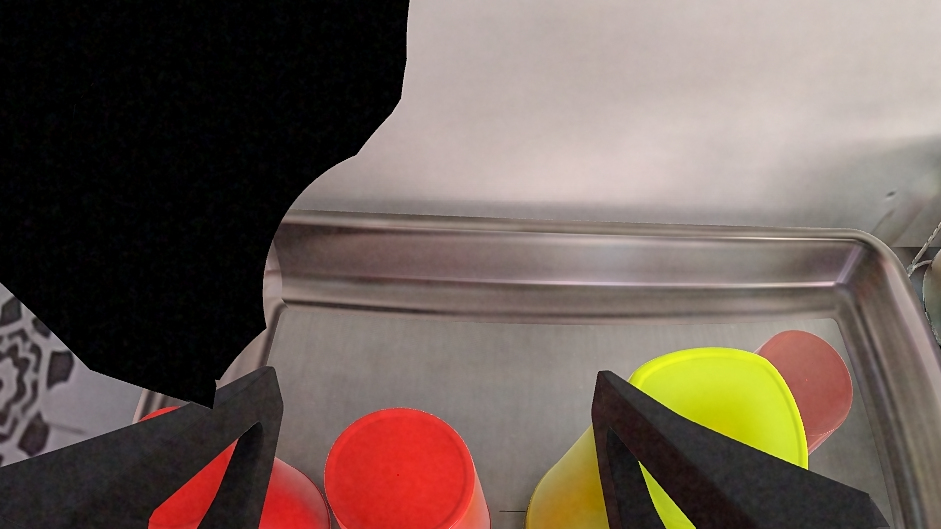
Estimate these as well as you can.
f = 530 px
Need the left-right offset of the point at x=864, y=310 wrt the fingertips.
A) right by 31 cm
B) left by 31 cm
A
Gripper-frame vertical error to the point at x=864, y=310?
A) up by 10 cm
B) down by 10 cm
B
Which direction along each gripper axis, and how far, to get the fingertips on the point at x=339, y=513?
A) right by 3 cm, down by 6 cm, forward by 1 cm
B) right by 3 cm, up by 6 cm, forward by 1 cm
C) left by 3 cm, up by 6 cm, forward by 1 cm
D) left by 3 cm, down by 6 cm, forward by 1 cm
D
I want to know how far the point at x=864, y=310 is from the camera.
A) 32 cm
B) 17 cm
A
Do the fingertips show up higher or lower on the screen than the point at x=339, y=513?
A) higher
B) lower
A
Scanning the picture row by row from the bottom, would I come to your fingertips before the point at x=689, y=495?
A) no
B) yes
A
